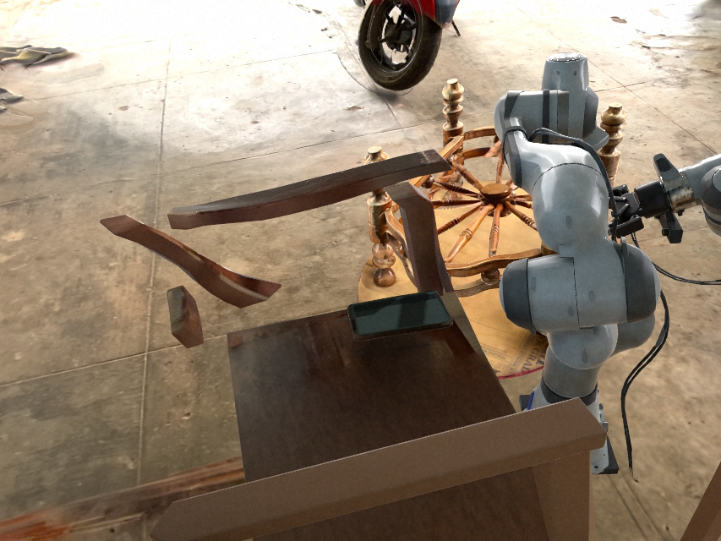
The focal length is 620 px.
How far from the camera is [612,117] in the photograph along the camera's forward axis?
1628 mm

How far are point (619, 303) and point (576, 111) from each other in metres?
0.408

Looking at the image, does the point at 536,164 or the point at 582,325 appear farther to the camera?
the point at 536,164

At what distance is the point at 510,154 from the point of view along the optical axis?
101.6cm

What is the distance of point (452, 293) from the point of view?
1181mm

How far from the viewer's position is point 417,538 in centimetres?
79.5

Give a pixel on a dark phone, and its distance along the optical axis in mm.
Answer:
[421,317], 1072 mm

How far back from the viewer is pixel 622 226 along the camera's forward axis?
1318mm

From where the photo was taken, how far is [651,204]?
4.329ft

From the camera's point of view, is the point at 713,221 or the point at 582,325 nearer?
the point at 582,325

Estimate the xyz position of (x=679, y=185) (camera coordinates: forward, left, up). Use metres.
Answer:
(1.290, -0.668, 0.178)

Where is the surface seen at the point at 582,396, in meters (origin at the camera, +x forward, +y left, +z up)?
(1.283, -0.463, -0.263)

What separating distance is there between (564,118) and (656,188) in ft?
1.204

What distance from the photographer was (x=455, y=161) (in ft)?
6.118

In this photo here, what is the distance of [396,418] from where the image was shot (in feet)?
3.100

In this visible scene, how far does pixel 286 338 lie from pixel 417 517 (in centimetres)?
40.4

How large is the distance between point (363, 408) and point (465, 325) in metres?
0.260

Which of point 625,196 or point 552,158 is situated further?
point 625,196
